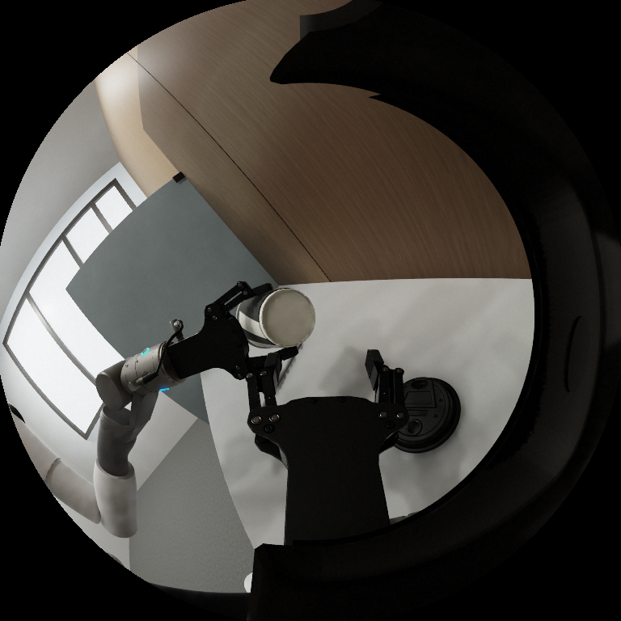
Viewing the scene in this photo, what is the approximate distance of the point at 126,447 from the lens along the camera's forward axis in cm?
19.8

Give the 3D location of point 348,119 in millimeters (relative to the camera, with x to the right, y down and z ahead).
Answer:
(51, -261, 215)

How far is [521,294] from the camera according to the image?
193 mm

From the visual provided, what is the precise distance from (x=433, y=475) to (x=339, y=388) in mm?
186

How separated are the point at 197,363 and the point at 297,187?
0.37 metres

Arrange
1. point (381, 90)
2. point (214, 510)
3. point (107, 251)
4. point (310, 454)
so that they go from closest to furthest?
point (381, 90)
point (310, 454)
point (107, 251)
point (214, 510)

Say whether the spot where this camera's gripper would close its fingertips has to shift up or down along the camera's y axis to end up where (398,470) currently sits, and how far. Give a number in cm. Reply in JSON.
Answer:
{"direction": "down", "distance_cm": 12.1}

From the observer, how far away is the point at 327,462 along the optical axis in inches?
3.29

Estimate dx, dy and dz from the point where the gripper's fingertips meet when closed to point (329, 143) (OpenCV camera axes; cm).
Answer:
(1.9, -29.5, 9.3)

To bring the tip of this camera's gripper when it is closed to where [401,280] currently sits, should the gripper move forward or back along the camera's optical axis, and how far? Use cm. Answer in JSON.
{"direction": "forward", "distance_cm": 22.6}

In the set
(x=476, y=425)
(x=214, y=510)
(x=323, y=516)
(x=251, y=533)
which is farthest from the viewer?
(x=214, y=510)

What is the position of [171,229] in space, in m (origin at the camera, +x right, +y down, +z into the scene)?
(-0.535, -0.313, 0.685)

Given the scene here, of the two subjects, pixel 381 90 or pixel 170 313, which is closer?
pixel 381 90

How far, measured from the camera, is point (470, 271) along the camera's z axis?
0.28 metres

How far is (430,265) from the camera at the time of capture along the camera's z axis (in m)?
0.33

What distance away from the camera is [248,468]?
0.906 feet

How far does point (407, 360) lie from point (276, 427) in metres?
0.22

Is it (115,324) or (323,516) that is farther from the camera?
(115,324)

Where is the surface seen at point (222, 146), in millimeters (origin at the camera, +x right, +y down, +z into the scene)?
(-222, -414, 412)

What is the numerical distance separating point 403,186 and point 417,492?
36.4 centimetres

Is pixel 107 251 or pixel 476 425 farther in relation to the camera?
pixel 107 251

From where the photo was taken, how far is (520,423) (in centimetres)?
0.9

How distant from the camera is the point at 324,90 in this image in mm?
189

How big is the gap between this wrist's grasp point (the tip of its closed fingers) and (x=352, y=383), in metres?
0.15

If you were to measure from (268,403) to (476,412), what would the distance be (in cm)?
19.7

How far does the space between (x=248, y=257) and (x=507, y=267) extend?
0.85m

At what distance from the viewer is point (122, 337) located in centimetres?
61.2
